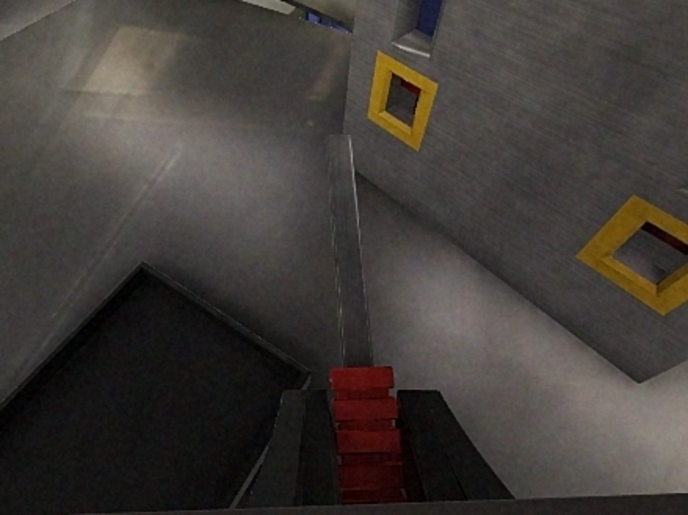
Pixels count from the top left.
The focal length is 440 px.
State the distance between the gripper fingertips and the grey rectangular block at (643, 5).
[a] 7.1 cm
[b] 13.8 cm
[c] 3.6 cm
[b] 13.8 cm
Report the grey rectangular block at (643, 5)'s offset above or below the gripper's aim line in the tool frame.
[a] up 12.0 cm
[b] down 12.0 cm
[a] up 12.0 cm
